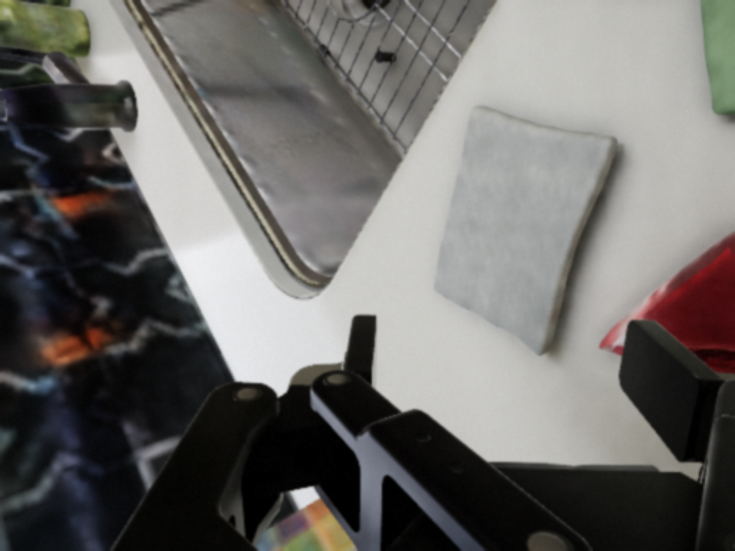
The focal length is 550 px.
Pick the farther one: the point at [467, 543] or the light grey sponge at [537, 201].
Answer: The light grey sponge at [537, 201]
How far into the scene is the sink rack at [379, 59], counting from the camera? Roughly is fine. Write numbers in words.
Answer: Twenty-five inches
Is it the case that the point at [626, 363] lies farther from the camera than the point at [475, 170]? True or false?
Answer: False
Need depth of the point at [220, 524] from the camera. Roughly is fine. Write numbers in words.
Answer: Three inches
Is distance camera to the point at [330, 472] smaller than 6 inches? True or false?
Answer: True
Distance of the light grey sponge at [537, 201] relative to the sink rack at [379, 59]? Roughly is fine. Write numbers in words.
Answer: Seventeen inches
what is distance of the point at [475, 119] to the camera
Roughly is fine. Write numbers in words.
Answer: Eleven inches
